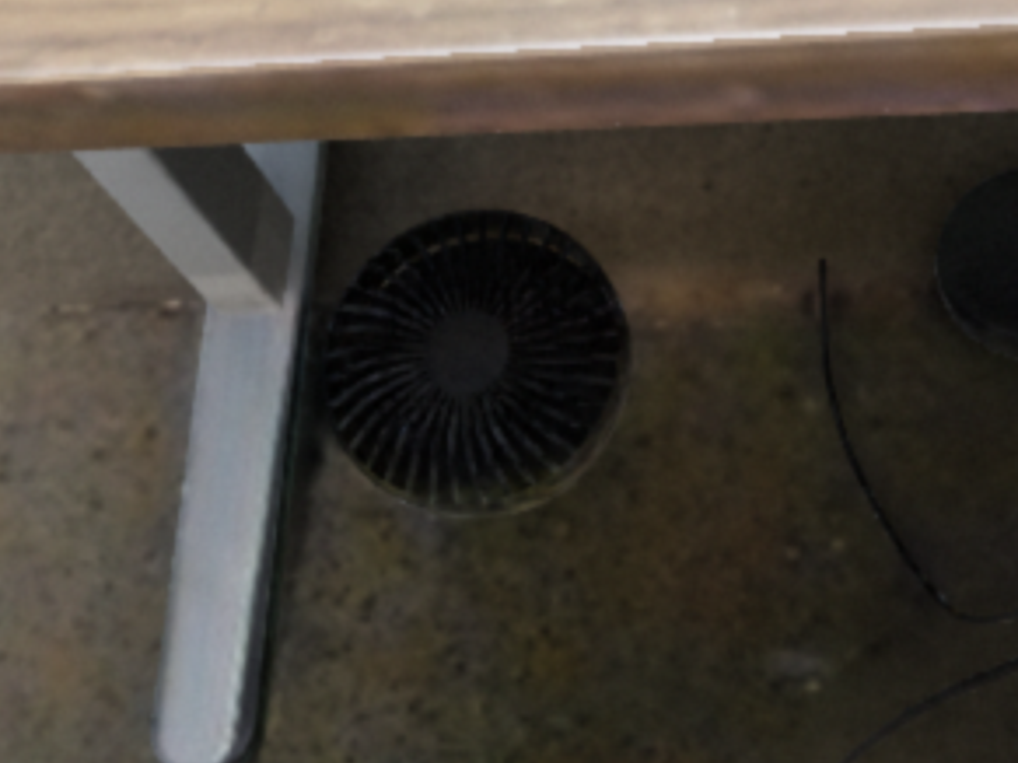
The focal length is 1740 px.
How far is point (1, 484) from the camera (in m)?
1.256
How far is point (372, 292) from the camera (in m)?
1.168
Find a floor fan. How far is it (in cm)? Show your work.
Location: (540, 351)
Endpoints: (321, 364), (633, 364)
Span in the image = 633 − 321 = 312 px
Actual span ≈ 21.2 cm
Depth = focal length × actual span ÷ span in the image = 1740 × 21.2 ÷ 312 = 118.2 cm
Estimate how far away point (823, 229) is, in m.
1.230
